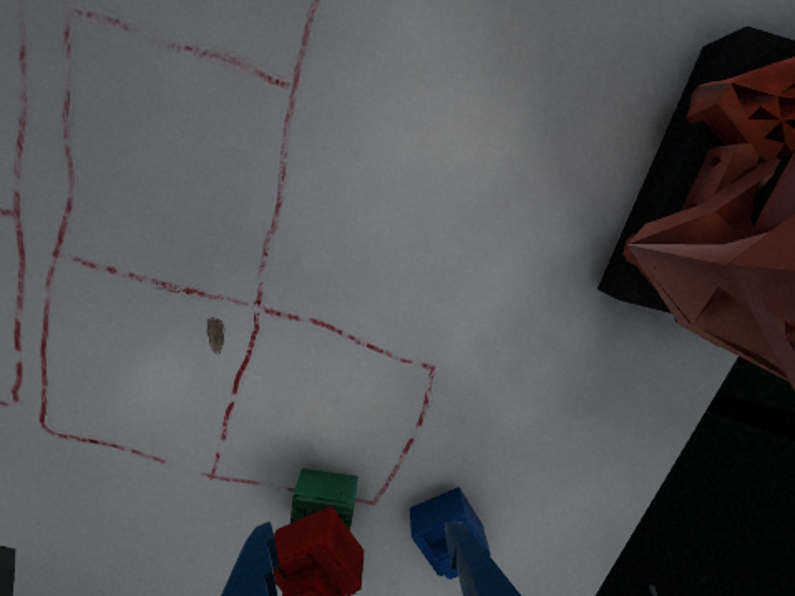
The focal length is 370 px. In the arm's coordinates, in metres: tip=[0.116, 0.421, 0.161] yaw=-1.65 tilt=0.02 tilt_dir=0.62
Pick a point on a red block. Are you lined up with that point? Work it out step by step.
Red block: at (329, 568)
Spot straight below the gripper: (393, 387)
Gap right in the image: about -0.027 m
Gap up in the image: about -0.059 m
Image right, in the arm's axes = (cos(yaw), sin(yaw)) = (cos(-1.65), sin(-1.65)) = (-0.079, -0.997)
Image up, in the arm's axes = (-sin(yaw), cos(yaw)) = (0.997, -0.079)
Move = gap right * image right + gap up * image up = -0.027 * (-0.079, -0.997) + (-0.059) * (0.997, -0.079) = (-0.057, 0.032) m
New position = tip + move = (0.116, 0.421) + (-0.057, 0.032) = (0.059, 0.453) m
Length of the move = sqrt((-0.057)^2 + 0.032^2) = 0.065 m
Lined up (within 0.02 m)? 0.065 >= 0.02, so no
